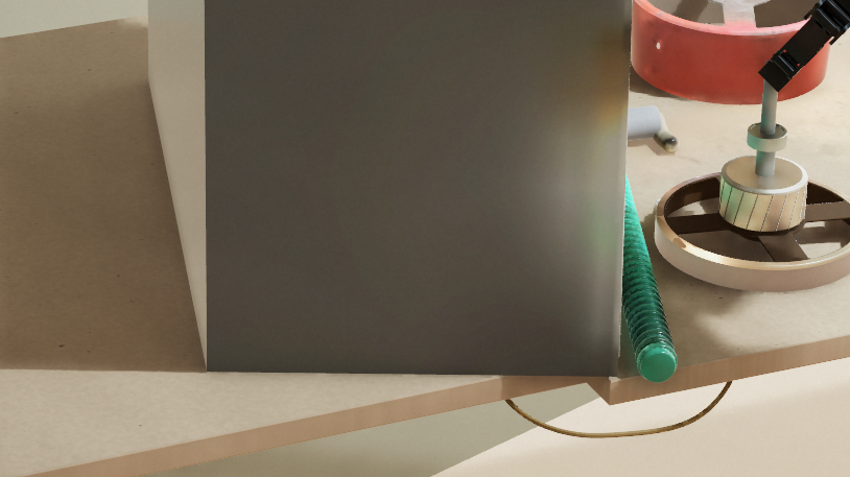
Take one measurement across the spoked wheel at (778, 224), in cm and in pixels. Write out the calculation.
Physical span ≈ 10.6 cm
Edge pixels: (718, 172), (841, 278)
Span in the image = √((841 − 718)² + (278 − 172)²) = 162 px
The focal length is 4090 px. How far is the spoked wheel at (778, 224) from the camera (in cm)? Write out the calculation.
Depth = focal length × physical span ÷ span in the image = 4090 × 10.6 ÷ 162 = 267.6 cm
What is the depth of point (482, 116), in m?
2.440
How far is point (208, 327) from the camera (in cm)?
248.6
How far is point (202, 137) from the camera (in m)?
2.457
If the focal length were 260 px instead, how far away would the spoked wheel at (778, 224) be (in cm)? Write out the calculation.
Depth = focal length × physical span ÷ span in the image = 260 × 10.6 ÷ 162 = 17.0 cm
